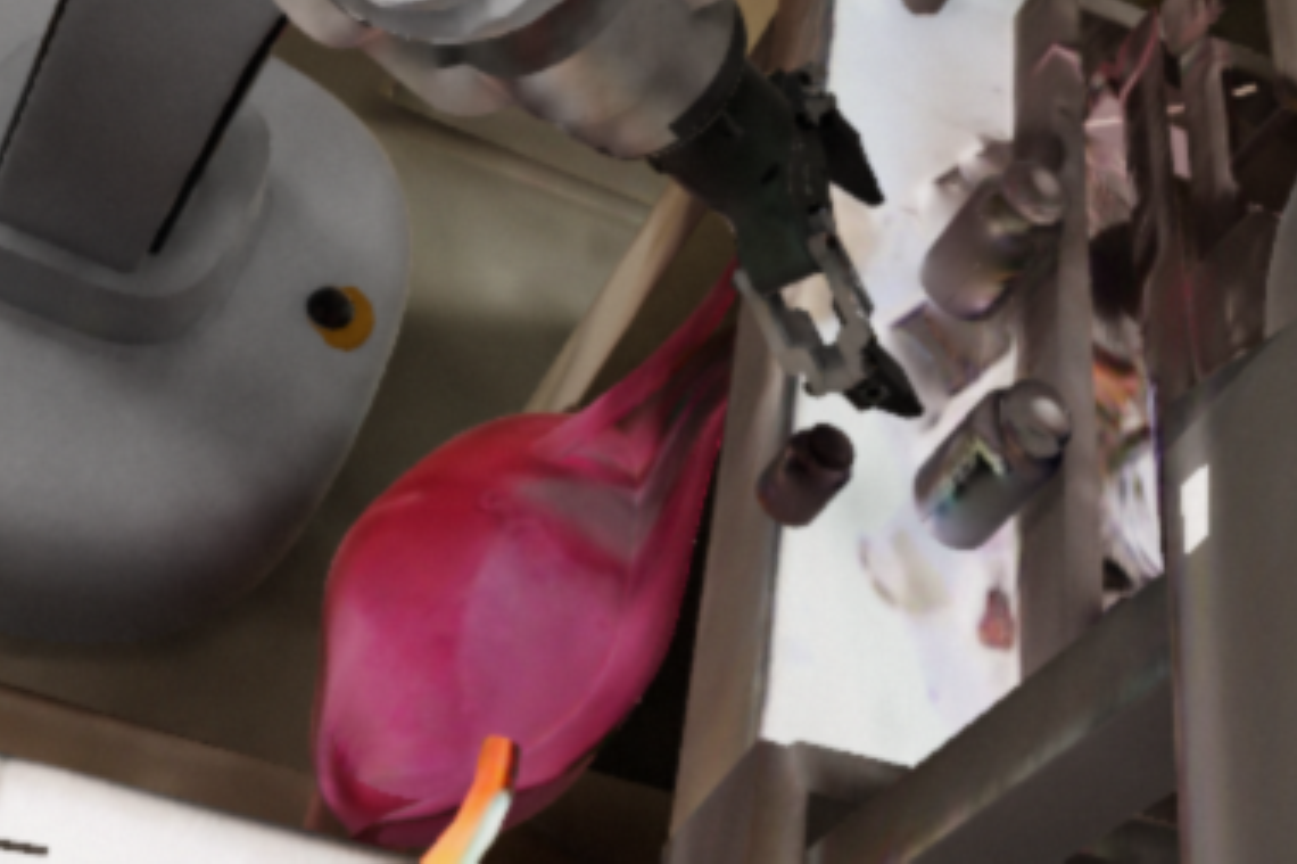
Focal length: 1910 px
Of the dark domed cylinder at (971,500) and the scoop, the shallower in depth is the scoop.
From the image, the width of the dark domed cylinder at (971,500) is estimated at 5 cm.
